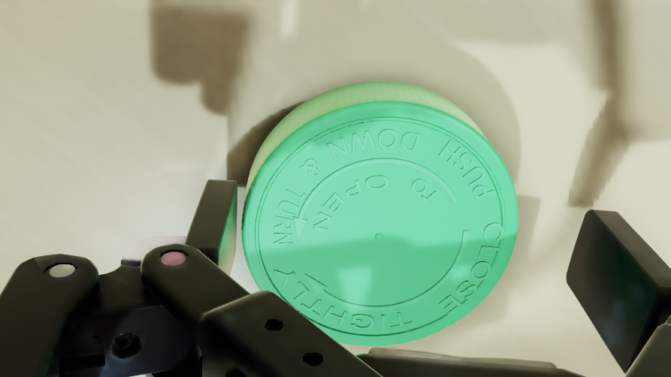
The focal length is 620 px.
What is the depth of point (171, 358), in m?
0.12
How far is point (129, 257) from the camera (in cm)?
12.2
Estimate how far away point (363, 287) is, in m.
0.16
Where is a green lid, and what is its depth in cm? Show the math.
Location: (330, 221)
Opposite edges: (266, 136), (493, 288)
Apparent span = sqrt((493 - 266)^2 + (288 - 136)^2) = 273 px
Real span: about 7.1 cm
Depth = focal length * real span / apparent span = 620 * 7.1 / 273 = 16.1 cm
